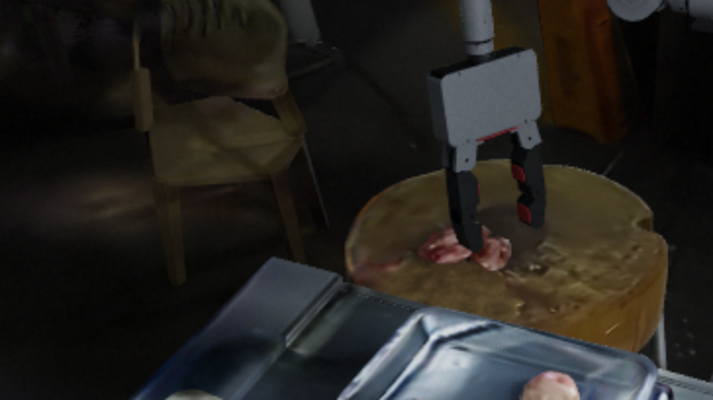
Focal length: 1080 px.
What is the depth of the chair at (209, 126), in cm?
330.3
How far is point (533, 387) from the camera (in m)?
1.409
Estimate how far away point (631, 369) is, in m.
1.452
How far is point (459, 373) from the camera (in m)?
1.492
